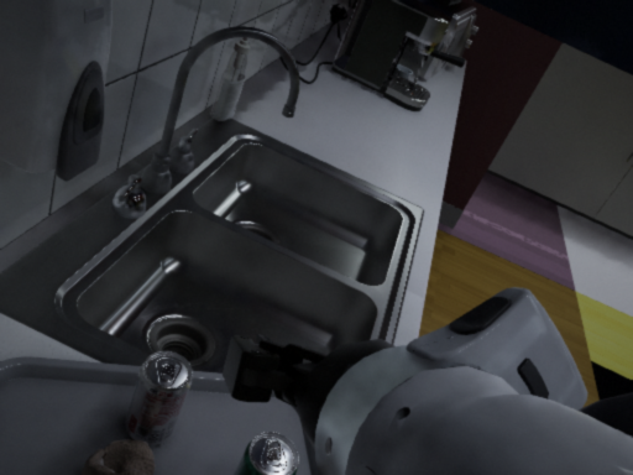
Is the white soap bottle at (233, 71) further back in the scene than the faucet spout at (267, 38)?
yes
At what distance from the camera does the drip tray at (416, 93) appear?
about 2.09 m
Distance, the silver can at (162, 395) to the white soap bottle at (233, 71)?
about 0.93 m
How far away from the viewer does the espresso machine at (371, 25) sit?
about 1.97 m
